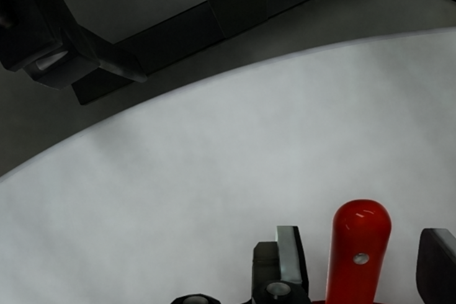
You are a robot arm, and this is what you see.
Tell me how much farther the gripper must advance to line up with pixel (409, 75).
9.2 cm

Say how far the tool tip is from pixel (26, 221).
16.0 cm

Is the gripper going to be short of pixel (167, 152) even after moving 16 cm in the direction it points?
no

Need the vertical delta between the gripper's pointing axis and pixel (167, 152) in end-effector coordinates.
0.8 cm up

In the left-right direction, how far is pixel (409, 75) from the fingers?
3.8 cm to the right

Tell me whether pixel (167, 152) sits left of the fingers.
yes

wrist camera: gripper needs up or down to point at pixel (409, 75)?
up

